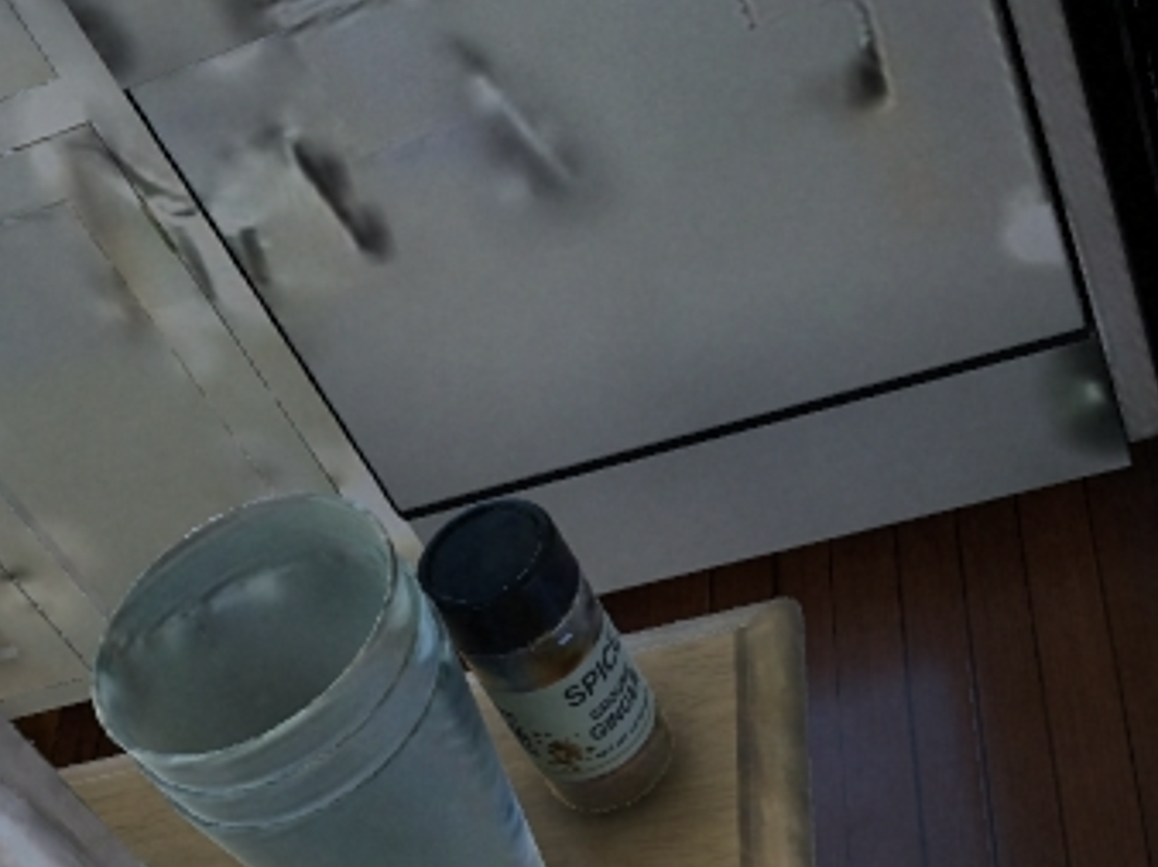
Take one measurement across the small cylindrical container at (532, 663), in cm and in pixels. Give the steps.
Real size ≈ 4.3 cm
Edge pixels: (483, 692), (609, 621)
Apparent size = √((609 - 483)² + (692 - 621)²) = 145 px
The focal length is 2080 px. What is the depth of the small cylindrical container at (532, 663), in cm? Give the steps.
Distance from the camera = focal length × real size / apparent size = 2080 × 4.3 / 145 = 61.7 cm
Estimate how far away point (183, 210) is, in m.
1.660
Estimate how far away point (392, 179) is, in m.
1.609
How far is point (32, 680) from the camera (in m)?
2.148
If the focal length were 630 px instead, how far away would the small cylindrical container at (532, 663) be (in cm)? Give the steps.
Distance from the camera = focal length × real size / apparent size = 630 × 4.3 / 145 = 18.7 cm
